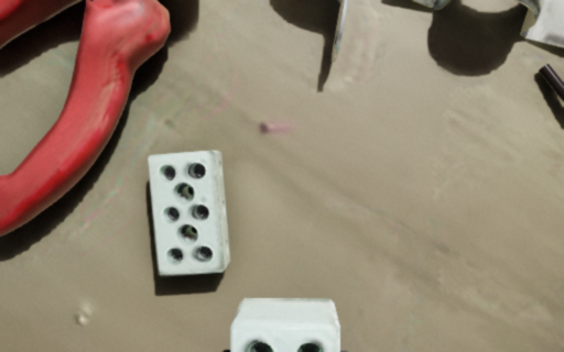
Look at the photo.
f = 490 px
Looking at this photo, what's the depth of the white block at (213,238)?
Close to 5.9 in.
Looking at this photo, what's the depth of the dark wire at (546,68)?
Close to 6.1 in.
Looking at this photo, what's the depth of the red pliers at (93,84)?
Close to 5.6 in.
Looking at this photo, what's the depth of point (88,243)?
Close to 6.5 in.
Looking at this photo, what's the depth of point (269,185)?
Close to 6.4 in.
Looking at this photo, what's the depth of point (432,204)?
Close to 6.4 in.
